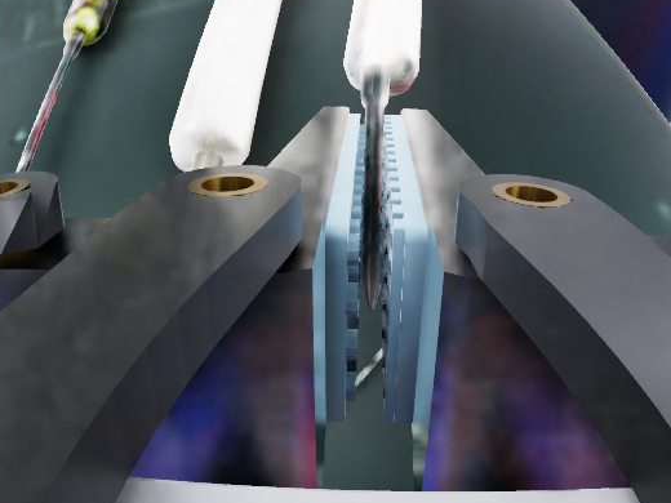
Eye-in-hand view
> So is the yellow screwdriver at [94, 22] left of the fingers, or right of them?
left
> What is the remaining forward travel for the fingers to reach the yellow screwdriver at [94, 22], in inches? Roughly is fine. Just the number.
3
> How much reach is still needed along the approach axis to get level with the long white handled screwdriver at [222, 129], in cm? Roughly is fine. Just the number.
3
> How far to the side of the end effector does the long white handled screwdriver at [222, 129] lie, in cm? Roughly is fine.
3 to the left
